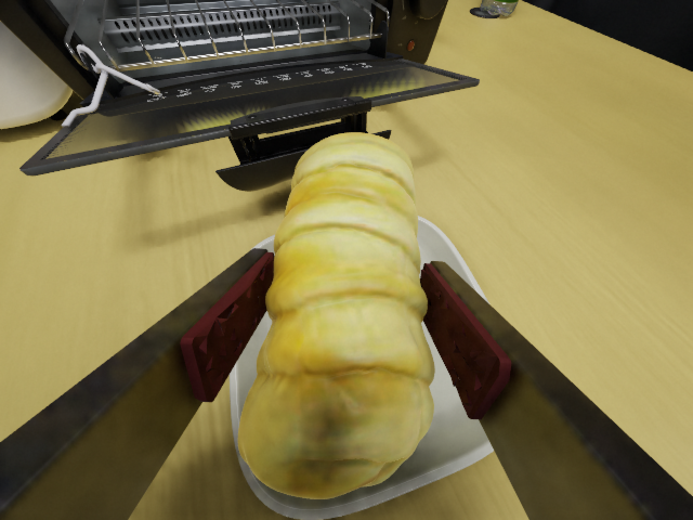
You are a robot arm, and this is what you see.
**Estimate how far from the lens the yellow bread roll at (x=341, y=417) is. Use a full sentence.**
From where the picture was taken, the yellow bread roll at (x=341, y=417) is about 4.4 centimetres away.

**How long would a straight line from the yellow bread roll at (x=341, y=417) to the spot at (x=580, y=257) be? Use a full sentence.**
The vector from the yellow bread roll at (x=341, y=417) to the spot at (x=580, y=257) has a length of 21.8 centimetres.

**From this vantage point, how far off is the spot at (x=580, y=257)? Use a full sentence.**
The z-distance from the camera to the spot at (x=580, y=257) is 15.9 centimetres.

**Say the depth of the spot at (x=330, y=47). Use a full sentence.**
The spot at (x=330, y=47) lies at roughly 25.4 centimetres from the camera.

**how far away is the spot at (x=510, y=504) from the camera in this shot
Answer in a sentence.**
The distance between the camera and the spot at (x=510, y=504) comes out to 9.5 centimetres.

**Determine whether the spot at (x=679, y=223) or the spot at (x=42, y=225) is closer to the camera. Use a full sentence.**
In the depth comparison of the spot at (x=679, y=223) and the spot at (x=42, y=225), the closer one is the spot at (x=42, y=225).

